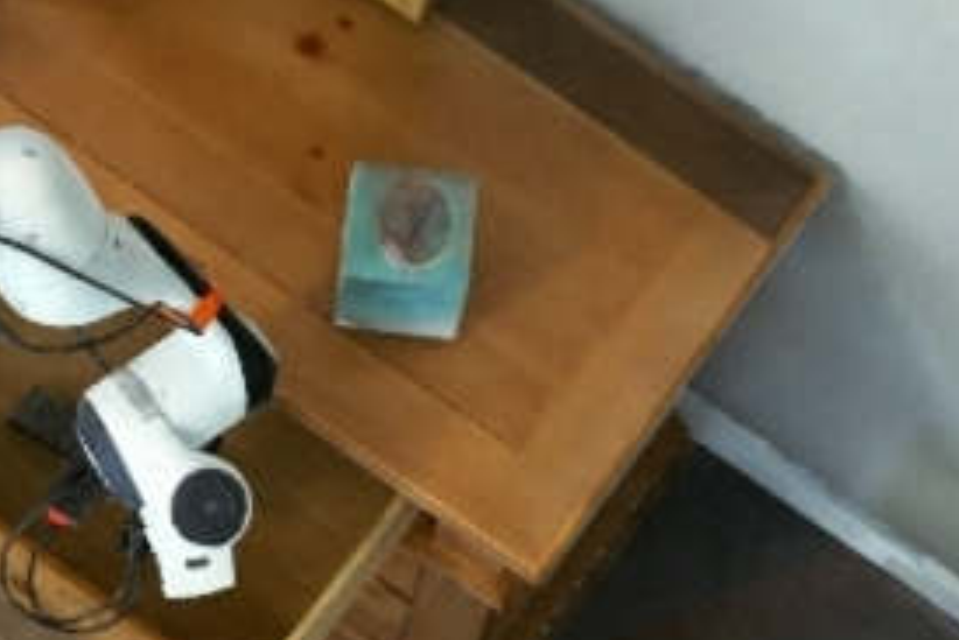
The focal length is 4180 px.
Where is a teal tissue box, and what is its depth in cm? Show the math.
Position in the image: (400, 232)
Endpoints: (343, 243), (472, 257)
Span in the image = sqrt((472 - 343)**2 + (257 - 243)**2) = 130 px
True span ~ 11.6 cm
Distance from the camera = focal length * true span / span in the image = 4180 * 11.6 / 130 = 373.0 cm
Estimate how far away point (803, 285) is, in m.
4.278
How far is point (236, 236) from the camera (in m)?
3.878
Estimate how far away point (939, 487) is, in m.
4.509
